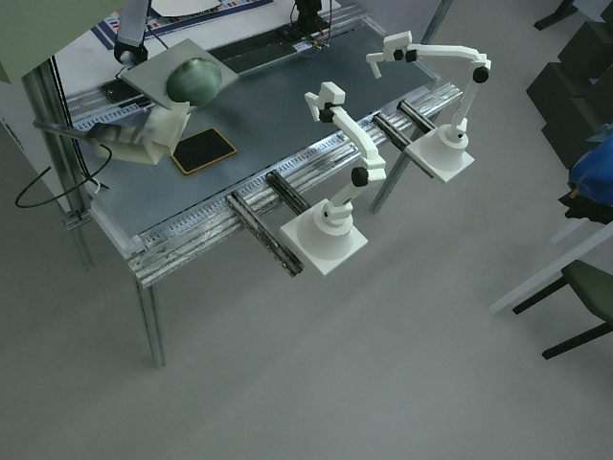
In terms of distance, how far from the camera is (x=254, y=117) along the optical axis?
1240 millimetres

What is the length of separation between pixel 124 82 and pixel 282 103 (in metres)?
0.43

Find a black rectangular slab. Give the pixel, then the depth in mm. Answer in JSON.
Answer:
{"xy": [193, 160], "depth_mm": 1101}

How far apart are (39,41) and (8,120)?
0.60 metres

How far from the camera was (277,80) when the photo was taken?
1.35 metres

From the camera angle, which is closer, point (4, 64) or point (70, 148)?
point (4, 64)

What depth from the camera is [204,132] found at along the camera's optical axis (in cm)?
115.7

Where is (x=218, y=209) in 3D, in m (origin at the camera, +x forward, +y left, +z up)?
(1.057, 0.208, 0.049)

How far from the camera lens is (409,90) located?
4.802ft

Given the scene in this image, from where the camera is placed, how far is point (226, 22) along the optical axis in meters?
1.44

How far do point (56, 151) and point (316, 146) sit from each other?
65.4cm

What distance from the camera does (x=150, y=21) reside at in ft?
4.44

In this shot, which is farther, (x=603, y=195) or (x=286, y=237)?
(x=603, y=195)

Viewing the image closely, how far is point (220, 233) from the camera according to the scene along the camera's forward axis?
3.381ft

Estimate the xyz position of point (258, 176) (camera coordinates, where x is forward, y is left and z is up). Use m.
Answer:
(1.136, 0.124, 0.136)

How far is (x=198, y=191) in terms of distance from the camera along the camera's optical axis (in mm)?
1067

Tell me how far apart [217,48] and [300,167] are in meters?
0.50

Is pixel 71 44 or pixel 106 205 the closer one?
pixel 106 205
